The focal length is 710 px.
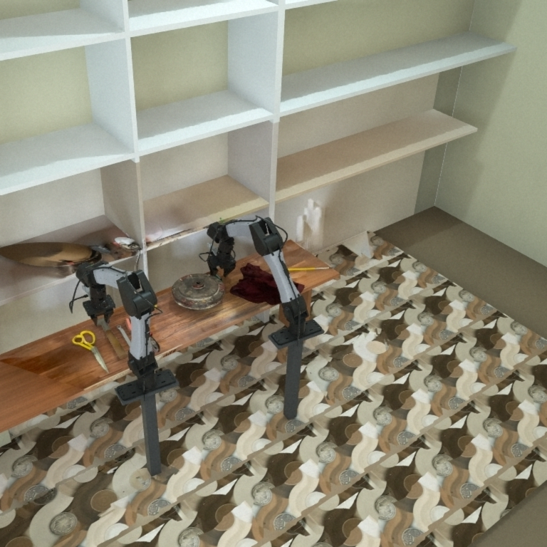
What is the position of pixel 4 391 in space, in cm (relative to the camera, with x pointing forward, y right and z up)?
(244.3, -92.8, -40.7)

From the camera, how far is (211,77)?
3.006 m

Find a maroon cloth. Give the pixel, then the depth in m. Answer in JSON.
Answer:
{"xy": [252, 281], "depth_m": 3.007}

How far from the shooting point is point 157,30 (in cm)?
237.2

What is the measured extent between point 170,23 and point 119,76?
0.253 m

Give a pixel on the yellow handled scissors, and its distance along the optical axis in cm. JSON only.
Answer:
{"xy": [97, 353], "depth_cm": 260.7}

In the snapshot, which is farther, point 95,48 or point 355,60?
point 355,60

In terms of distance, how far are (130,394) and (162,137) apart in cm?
95.6

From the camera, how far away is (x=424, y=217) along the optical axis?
176.44 inches

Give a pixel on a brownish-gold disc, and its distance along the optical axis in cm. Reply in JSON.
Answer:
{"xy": [28, 253], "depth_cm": 271.4}

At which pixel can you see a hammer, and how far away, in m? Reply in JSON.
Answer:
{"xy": [115, 340], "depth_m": 2.639}

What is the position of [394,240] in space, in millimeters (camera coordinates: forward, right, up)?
(4247, 724, 199)

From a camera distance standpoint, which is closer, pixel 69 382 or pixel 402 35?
pixel 69 382

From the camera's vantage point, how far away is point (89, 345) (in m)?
2.640

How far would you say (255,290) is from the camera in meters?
2.947

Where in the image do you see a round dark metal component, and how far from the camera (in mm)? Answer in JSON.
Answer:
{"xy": [186, 290], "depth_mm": 2814}

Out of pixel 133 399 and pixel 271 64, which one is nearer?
pixel 133 399

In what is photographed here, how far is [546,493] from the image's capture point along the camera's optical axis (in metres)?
2.779

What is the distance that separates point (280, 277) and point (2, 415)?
1.081 m

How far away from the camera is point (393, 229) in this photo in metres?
4.346

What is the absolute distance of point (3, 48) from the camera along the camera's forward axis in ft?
6.978

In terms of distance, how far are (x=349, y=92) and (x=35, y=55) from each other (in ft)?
4.374
